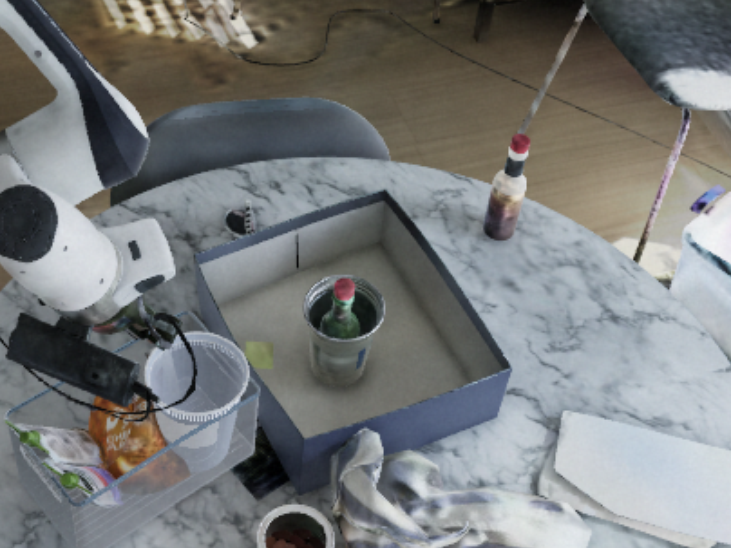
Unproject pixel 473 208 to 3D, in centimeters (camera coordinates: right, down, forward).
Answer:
(15.3, -9.2, 194.0)

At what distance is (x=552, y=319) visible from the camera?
5.974ft

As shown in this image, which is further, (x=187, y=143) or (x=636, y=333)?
(x=187, y=143)

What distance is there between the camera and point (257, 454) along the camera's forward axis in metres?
1.63

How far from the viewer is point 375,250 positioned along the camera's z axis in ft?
6.02

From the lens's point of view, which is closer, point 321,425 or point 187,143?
point 321,425

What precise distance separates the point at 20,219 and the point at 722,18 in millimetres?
1935

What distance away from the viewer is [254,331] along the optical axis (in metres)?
1.75

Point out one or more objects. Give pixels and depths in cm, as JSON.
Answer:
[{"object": "striped dish cloth", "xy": [391, 541], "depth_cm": 152.3}, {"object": "clear plastic bin", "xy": [80, 527], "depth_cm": 146.1}, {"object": "white papers", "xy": [670, 496], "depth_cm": 164.1}, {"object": "white packet", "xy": [75, 447], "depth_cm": 152.8}, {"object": "flat black square", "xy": [261, 476], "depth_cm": 161.5}]

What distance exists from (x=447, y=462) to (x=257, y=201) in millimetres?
485

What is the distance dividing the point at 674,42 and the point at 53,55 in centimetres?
170.8

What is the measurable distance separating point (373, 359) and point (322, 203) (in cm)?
28.2

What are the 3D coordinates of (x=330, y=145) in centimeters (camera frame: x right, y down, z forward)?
(-5.2, -18.9, 200.7)

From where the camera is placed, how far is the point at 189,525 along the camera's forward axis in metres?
1.56

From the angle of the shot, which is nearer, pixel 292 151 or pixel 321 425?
pixel 321 425

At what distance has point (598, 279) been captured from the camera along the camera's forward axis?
1.88 m

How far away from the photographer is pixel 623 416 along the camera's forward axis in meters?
1.73

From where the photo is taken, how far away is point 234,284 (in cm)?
176.0
